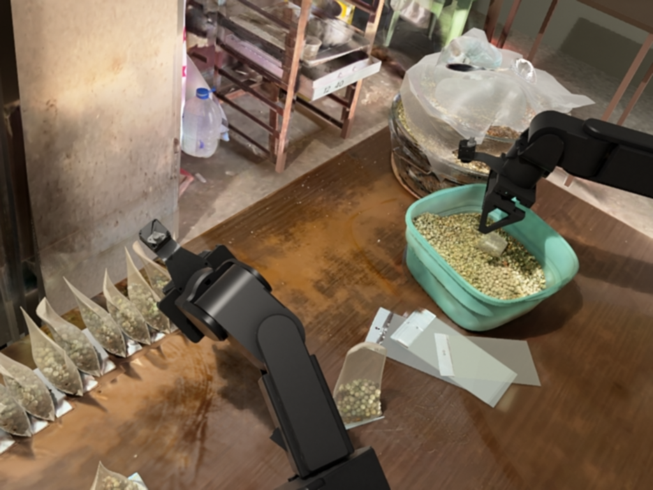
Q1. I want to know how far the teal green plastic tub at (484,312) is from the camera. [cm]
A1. 96 cm

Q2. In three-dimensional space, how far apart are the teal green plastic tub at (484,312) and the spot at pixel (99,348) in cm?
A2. 58 cm

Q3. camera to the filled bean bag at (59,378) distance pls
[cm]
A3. 77 cm

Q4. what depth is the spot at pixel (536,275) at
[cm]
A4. 110 cm

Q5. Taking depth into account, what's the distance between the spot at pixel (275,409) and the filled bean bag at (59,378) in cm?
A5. 34 cm

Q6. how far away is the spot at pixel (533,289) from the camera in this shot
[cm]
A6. 108 cm

